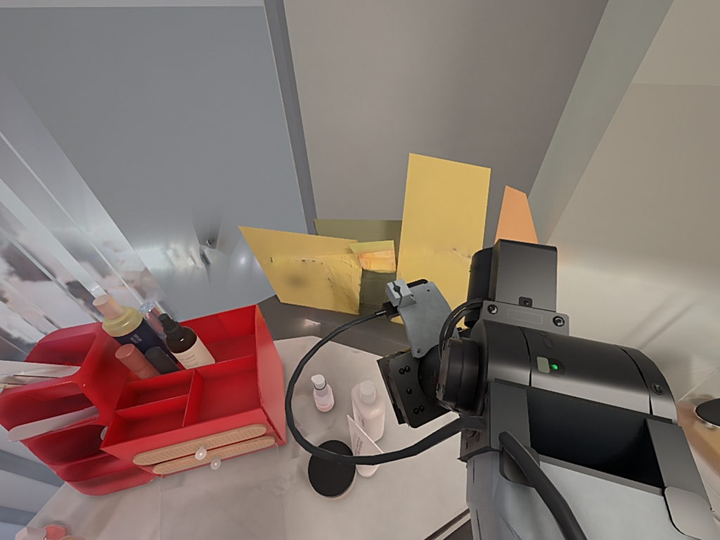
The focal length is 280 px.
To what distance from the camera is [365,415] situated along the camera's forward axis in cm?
45.8

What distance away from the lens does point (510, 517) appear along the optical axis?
9.0 cm

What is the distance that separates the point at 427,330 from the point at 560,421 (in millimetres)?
171

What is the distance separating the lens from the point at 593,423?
0.106 meters

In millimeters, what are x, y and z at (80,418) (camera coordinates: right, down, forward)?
(-436, 231, 440)

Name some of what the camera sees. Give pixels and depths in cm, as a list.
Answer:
- yellow-orange paper [378, 256]: 83.1 cm
- dark bottle [192, 351]: 45.8 cm

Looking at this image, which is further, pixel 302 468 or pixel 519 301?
pixel 302 468

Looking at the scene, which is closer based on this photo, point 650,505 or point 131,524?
point 650,505

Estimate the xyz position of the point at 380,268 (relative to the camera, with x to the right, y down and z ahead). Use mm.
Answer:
(63, -5, 856)

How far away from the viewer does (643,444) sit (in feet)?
0.334

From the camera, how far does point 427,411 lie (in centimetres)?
26.8

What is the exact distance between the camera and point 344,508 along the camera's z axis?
47.5cm

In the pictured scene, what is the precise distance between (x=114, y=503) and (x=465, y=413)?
0.679 metres

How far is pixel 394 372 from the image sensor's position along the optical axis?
0.271 metres

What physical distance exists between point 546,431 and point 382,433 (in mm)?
517

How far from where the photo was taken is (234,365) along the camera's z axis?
1.635 feet

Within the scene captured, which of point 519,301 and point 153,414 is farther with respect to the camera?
point 153,414

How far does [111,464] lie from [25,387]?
0.227 meters
